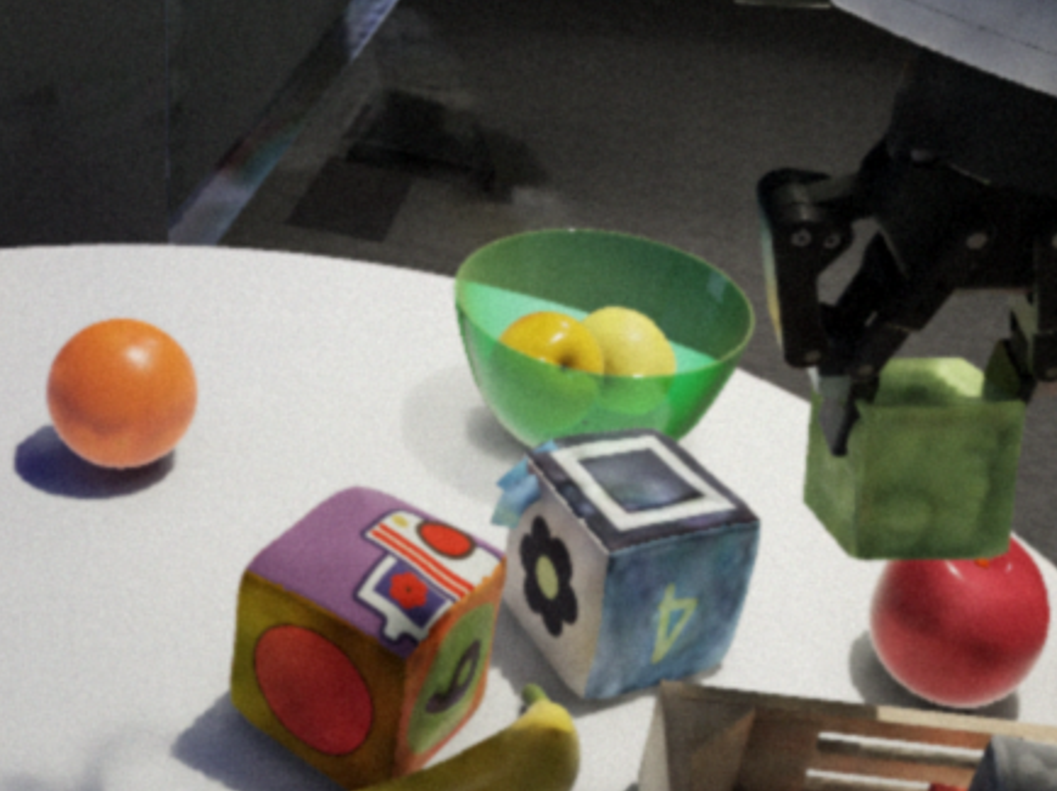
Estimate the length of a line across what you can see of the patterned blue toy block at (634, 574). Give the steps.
Real size ≈ 11.0 cm
Endpoints: (610, 431), (653, 686)
Size in pixels = √((653 - 610)² + (686 - 431)²) = 259 px
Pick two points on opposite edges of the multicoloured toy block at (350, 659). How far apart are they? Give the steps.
Real size ≈ 10.5 cm
Endpoints: (302, 757), (425, 511)
Size in pixels = √((425 - 302)² + (757 - 511)²) = 275 px
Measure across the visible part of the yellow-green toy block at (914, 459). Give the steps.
Real size ≈ 7.4 cm
Endpoints: (806, 459), (1018, 459)
Size in pixels = 1018 - 806 = 212 px
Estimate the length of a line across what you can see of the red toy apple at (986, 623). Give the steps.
Real size ≈ 7.3 cm
Endpoints: (872, 644), (1049, 612)
Size in pixels = √((1049 - 872)² + (644 - 612)²) = 180 px
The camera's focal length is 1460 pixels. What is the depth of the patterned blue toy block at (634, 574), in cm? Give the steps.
Depth = focal length × real size / size in pixels = 1460 × 11.0 / 259 = 62.0 cm
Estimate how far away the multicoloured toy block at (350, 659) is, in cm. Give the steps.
Depth = focal length × real size / size in pixels = 1460 × 10.5 / 275 = 55.7 cm
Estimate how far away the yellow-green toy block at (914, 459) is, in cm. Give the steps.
Depth = focal length × real size / size in pixels = 1460 × 7.4 / 212 = 51.0 cm
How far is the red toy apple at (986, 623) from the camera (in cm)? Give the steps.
Depth = focal length × real size / size in pixels = 1460 × 7.3 / 180 = 59.2 cm
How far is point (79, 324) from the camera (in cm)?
82.3
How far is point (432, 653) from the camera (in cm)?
52.7
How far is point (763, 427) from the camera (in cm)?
80.7
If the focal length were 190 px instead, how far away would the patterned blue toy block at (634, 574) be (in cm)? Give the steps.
Depth = focal length × real size / size in pixels = 190 × 11.0 / 259 = 8.1 cm
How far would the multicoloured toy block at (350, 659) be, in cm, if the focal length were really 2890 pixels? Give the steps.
Depth = focal length × real size / size in pixels = 2890 × 10.5 / 275 = 110.3 cm
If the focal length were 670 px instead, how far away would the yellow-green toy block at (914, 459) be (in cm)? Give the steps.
Depth = focal length × real size / size in pixels = 670 × 7.4 / 212 = 23.4 cm
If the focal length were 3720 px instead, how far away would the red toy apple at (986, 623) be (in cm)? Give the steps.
Depth = focal length × real size / size in pixels = 3720 × 7.3 / 180 = 150.9 cm
